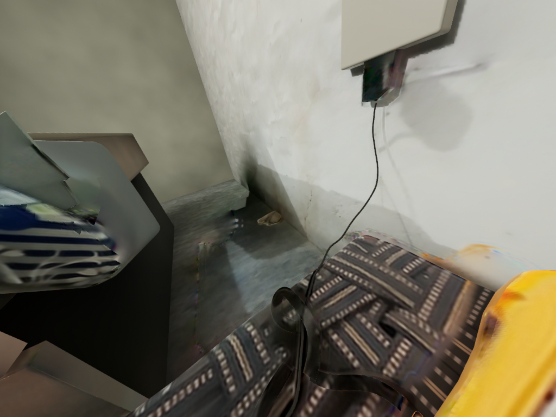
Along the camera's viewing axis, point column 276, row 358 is 18.1 cm out.
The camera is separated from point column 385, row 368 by 16.7 cm.
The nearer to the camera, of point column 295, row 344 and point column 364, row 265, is point column 295, row 344.
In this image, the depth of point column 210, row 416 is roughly 15.4 cm.
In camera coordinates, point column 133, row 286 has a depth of 55.4 cm.
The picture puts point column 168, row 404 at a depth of 15.9 cm.
